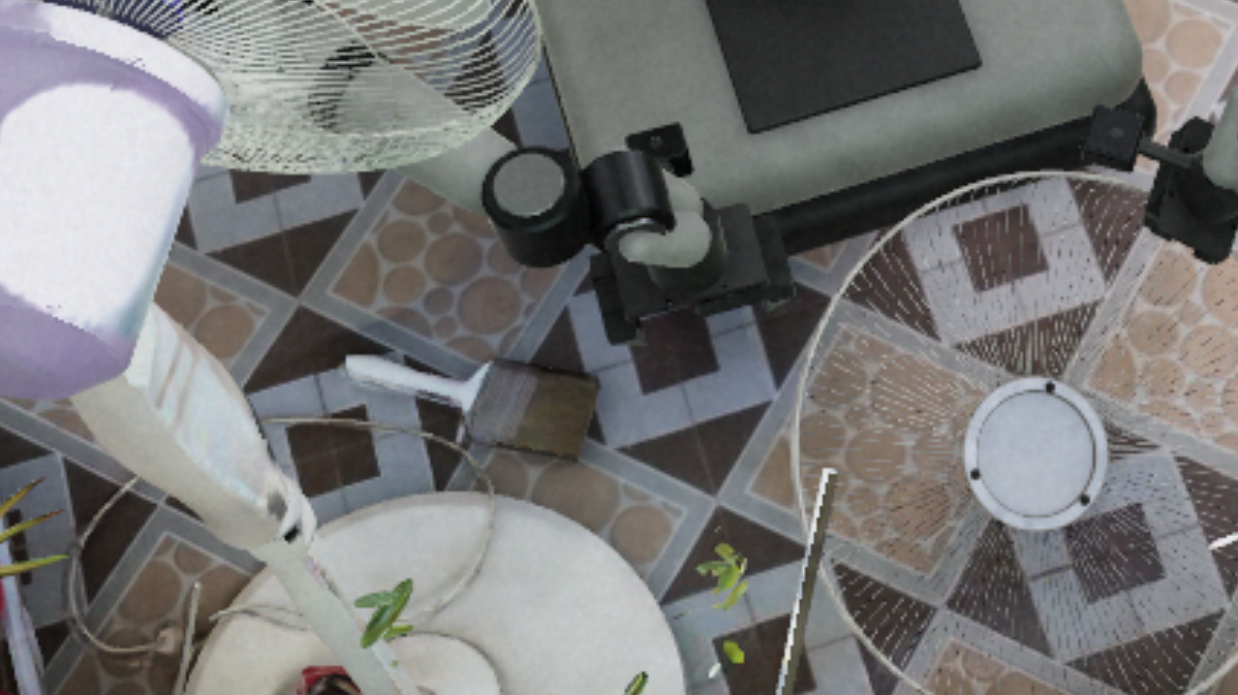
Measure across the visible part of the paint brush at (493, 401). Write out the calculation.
Physical span ≈ 21.4 cm
Opposite edges: (351, 376), (589, 418)
Apparent span = √((589 − 351)² + (418 − 376)²) = 242 px
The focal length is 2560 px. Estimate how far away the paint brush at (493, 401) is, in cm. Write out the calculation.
Depth = focal length × physical span / apparent span = 2560 × 21.4 / 242 = 226.4 cm
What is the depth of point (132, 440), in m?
1.440
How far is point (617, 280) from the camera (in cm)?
178.6
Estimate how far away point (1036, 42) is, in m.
2.106
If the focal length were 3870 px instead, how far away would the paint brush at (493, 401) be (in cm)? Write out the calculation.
Depth = focal length × physical span / apparent span = 3870 × 21.4 / 242 = 342.2 cm
